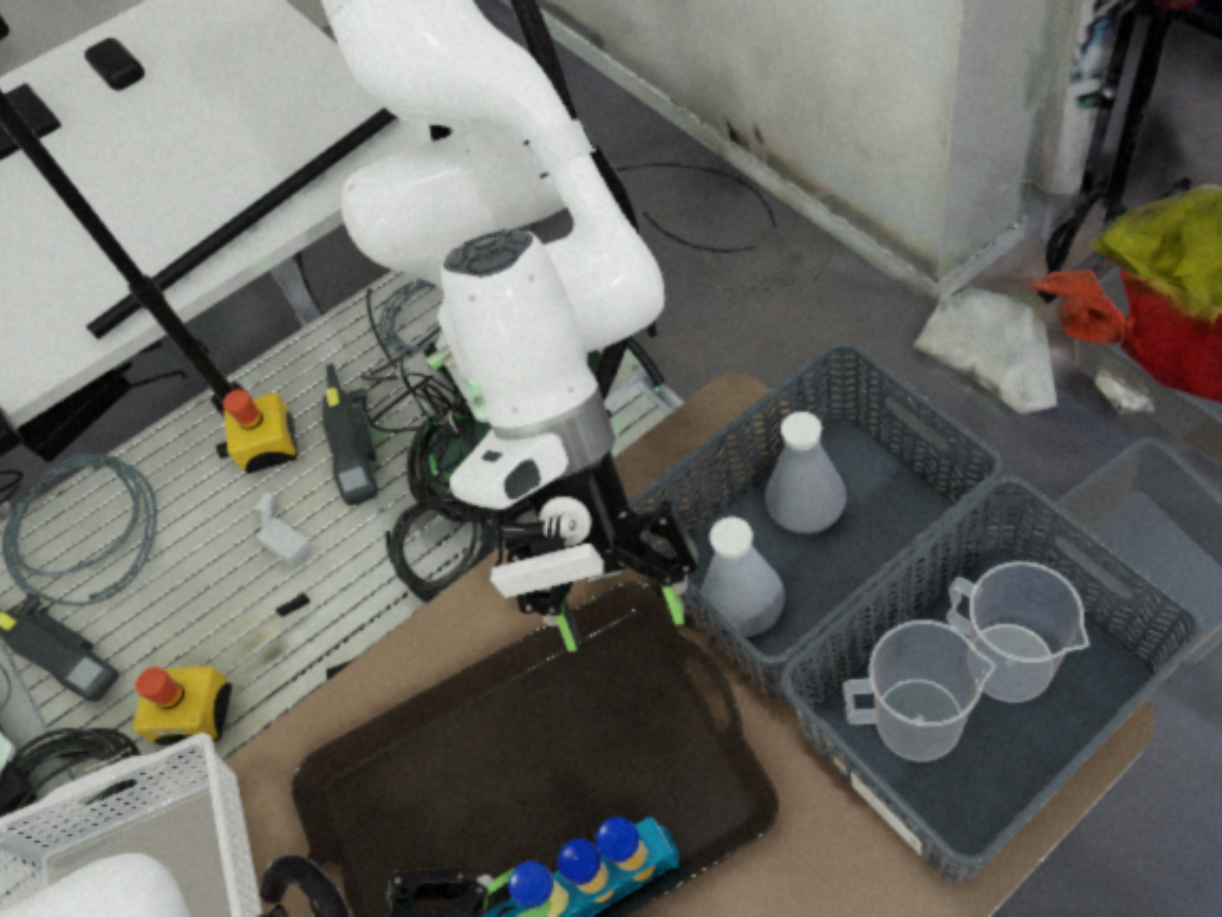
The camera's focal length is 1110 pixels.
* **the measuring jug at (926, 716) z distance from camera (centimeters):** 104.1
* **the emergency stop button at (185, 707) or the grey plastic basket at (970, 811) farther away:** emergency stop button
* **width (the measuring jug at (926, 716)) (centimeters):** 9.4
